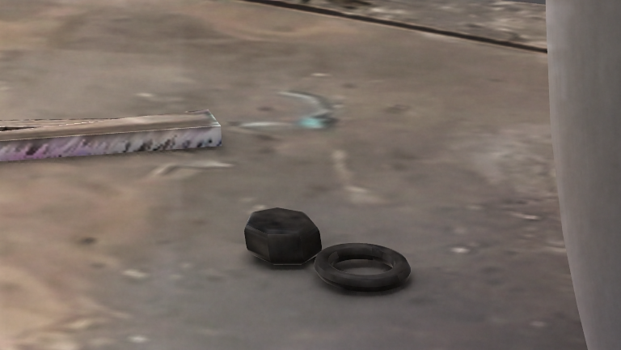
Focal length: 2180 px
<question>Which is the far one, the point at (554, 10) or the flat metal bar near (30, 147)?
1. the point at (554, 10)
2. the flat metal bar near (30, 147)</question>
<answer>2</answer>
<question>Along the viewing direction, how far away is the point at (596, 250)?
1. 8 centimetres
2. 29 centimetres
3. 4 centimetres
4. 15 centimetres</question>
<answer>2</answer>
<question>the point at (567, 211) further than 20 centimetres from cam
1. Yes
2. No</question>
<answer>1</answer>
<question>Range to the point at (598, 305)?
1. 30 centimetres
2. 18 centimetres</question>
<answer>1</answer>
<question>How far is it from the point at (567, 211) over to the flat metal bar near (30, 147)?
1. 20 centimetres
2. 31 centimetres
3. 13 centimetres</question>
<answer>2</answer>
